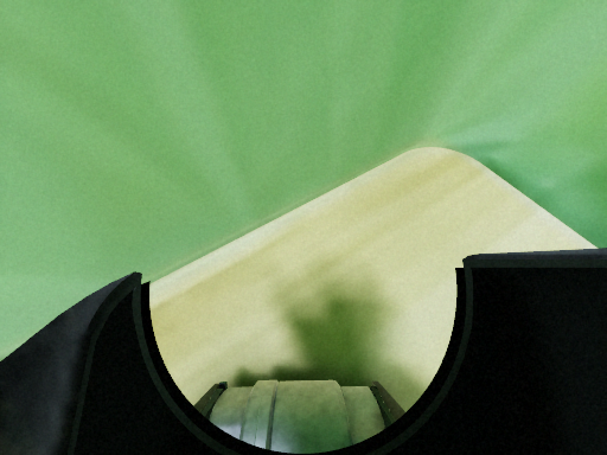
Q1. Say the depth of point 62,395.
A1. 1.2 centimeters

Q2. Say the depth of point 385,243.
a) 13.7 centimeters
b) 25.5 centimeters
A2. a

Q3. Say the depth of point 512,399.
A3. 1.2 centimeters

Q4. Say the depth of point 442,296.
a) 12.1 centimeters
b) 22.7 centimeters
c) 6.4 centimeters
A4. a

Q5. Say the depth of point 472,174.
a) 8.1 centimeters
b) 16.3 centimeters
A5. b

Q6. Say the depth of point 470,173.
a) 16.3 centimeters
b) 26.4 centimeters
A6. a

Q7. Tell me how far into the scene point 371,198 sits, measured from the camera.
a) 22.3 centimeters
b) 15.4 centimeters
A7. b

